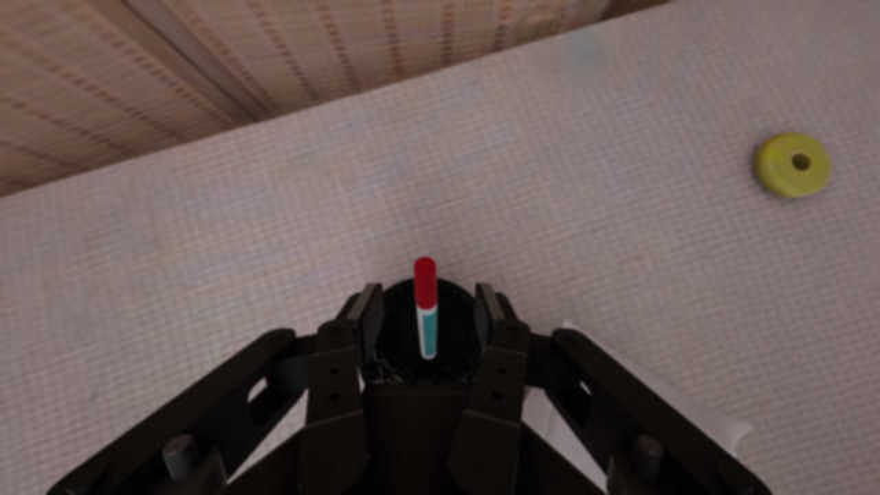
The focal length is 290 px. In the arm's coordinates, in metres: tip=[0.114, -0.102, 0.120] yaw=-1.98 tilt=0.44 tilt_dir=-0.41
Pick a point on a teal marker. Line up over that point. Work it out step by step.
Teal marker: pixel (426, 336)
Going straight down, the gripper lands at: (430, 299)
Error right in the image ≈ -0.004 m
Error up in the image ≈ -0.030 m
Image right, in the arm's axes = (cos(yaw), sin(yaw)) = (cos(-1.98), sin(-1.98)) = (-0.398, -0.917)
Image up, in the arm's axes = (-sin(yaw), cos(yaw)) = (0.917, -0.398)
Move = error right · image right + error up · image up = -0.004 · (-0.398, -0.917) + (-0.030) · (0.917, -0.398) = (-0.026, 0.016) m
Target = tip + move = (0.114, -0.102) + (-0.026, 0.016) = (0.088, -0.086) m
Length of the move = √((-0.026)² + 0.016²) = 0.031 m
Lined up before the move (within 0.02 m)? 0.031 ≥ 0.02, so no
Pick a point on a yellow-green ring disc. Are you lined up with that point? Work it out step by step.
Yellow-green ring disc: pixel (785, 164)
Going straight down, the gripper lands at: (430, 299)
Error right in the image ≈ 0.350 m
Error up in the image ≈ 0.130 m
Image right, in the arm's axes = (cos(yaw), sin(yaw)) = (cos(-1.98), sin(-1.98)) = (-0.398, -0.917)
Image up, in the arm's axes = (-sin(yaw), cos(yaw)) = (0.917, -0.398)
Move = error right · image right + error up · image up = 0.350 · (-0.398, -0.917) + 0.130 · (0.917, -0.398) = (-0.020, -0.373) m
Target = tip + move = (0.114, -0.102) + (-0.020, -0.373) = (0.094, -0.475) m
Length of the move = √((-0.020)² + (-0.373)²) = 0.374 m
Lined up (within 0.02 m)? 0.374 ≥ 0.02, so no
